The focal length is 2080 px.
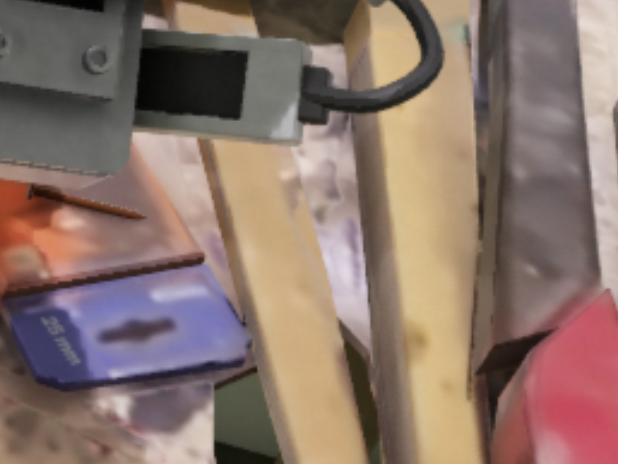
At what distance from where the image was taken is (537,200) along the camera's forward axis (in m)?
0.624

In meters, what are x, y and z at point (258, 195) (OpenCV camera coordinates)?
(-0.015, -0.011, 0.634)

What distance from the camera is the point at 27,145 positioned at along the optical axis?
39.6 centimetres

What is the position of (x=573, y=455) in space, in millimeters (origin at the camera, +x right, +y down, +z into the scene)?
(68, 57, 547)

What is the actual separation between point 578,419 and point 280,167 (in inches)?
5.41

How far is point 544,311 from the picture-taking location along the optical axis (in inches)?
23.13

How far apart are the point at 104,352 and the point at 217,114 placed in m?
0.185

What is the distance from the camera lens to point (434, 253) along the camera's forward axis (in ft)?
2.036

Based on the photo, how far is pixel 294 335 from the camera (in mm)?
599

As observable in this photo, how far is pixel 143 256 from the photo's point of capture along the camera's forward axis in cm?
60.3

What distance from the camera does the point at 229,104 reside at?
0.407 meters

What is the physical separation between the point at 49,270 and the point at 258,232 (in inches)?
2.73

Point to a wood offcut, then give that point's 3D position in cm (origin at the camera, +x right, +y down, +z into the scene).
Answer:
[292,301], at (-0.5, 2.0, 60.8)

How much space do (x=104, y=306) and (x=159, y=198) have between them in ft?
0.150

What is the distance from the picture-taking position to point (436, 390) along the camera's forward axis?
0.583 metres
